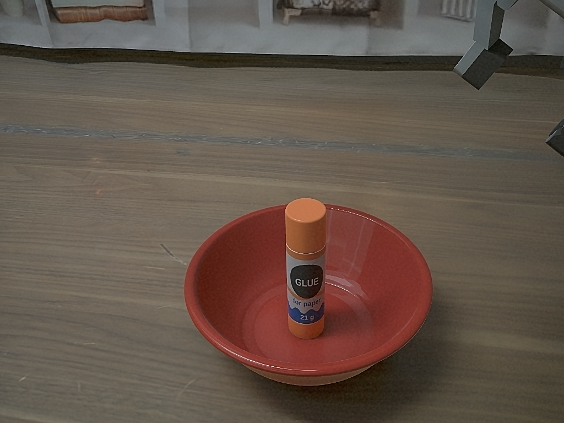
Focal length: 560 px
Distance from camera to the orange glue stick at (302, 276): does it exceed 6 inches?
Yes.
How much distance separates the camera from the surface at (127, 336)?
Approx. 16 inches.
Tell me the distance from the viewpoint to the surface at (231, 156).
Approx. 24 inches.
